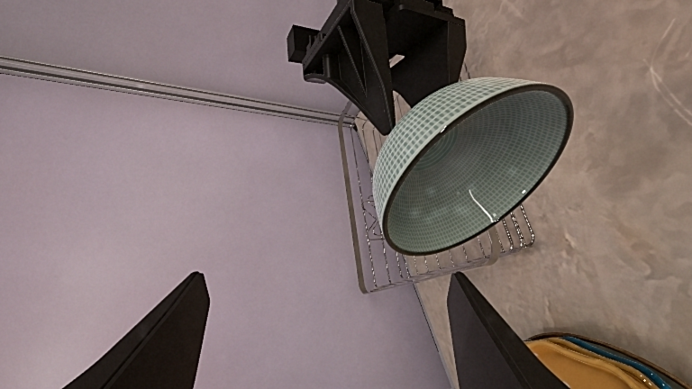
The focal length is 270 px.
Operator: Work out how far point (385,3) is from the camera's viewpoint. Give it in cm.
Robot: Around 17.8 cm
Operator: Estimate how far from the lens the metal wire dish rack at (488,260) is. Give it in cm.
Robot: Around 26.1 cm
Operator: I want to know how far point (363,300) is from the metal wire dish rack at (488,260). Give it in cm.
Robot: Around 34.4 cm
